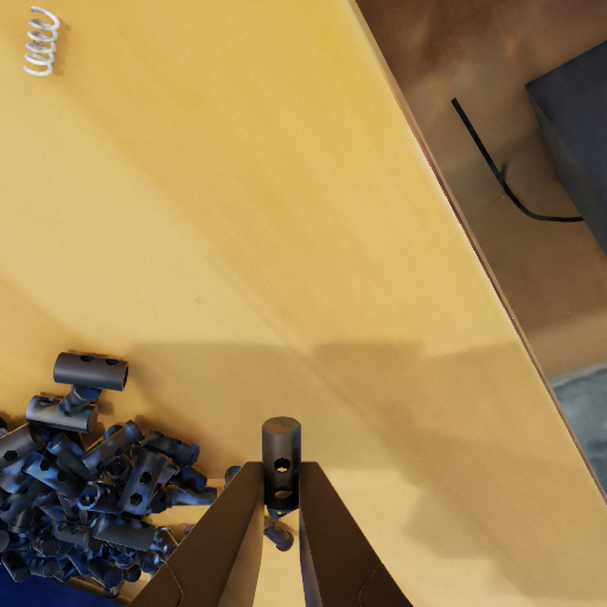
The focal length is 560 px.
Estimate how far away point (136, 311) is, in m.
0.14
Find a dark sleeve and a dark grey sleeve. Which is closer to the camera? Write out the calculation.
Dark sleeve: at (285, 451), depth: about 11.6 cm
Dark grey sleeve: at (97, 377), depth: about 14.9 cm
Compare the depths: 11.6 < 14.9
Closer to the camera: dark sleeve
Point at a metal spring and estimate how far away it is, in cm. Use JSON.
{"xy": [44, 51], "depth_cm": 9.5}
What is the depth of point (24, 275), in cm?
13.5
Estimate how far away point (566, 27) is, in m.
0.56
